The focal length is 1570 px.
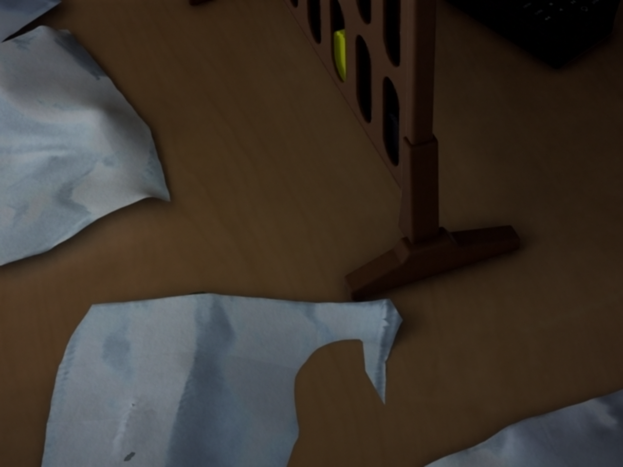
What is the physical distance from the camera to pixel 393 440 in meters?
0.721

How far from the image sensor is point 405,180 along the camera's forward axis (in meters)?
0.752

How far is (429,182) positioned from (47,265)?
8.05 inches

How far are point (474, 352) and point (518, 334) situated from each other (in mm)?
24

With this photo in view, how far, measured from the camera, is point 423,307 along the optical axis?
77.6 centimetres

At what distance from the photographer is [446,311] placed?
0.774 meters

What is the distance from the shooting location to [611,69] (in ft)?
2.939

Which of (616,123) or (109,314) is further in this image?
(616,123)

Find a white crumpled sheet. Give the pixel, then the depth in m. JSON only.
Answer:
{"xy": [188, 384], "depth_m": 0.729}

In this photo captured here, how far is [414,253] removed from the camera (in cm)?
76.8

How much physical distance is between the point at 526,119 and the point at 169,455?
0.970 ft

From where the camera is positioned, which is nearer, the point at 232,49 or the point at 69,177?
the point at 69,177

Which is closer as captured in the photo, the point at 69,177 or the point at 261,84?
the point at 69,177

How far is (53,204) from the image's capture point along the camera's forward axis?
82.5cm

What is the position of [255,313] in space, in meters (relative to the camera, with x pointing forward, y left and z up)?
(0.768, 0.028, -0.039)

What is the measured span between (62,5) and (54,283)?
0.231 metres

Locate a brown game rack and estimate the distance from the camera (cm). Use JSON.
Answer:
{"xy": [395, 51], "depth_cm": 74.5}

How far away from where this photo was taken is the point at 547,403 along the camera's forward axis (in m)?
0.732

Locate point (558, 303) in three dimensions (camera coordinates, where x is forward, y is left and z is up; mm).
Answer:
(775, -122, -35)
